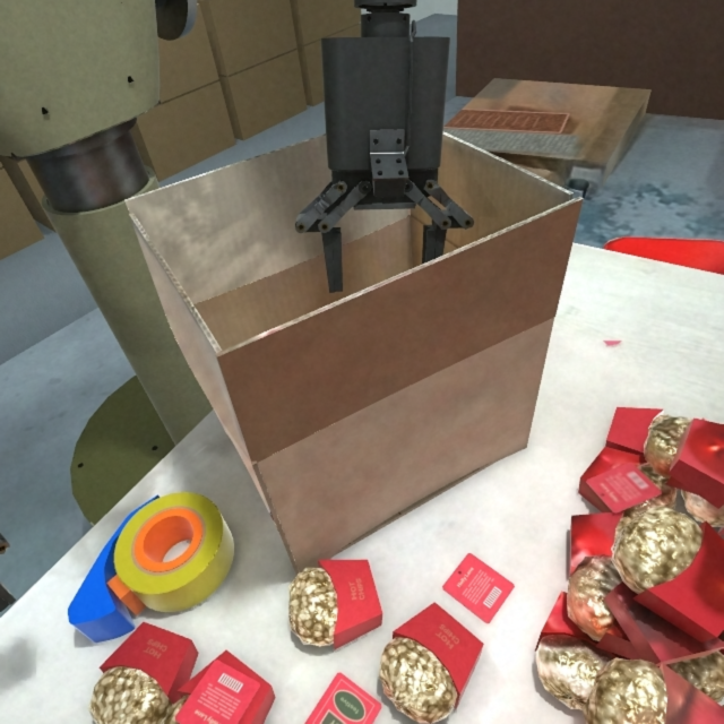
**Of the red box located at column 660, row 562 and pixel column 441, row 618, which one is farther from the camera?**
Pixel column 441, row 618.

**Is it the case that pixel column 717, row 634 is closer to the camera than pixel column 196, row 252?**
Yes.

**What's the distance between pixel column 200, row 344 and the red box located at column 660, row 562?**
Approx. 38.0 cm.

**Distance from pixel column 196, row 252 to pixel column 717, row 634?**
Approx. 55.5 cm.

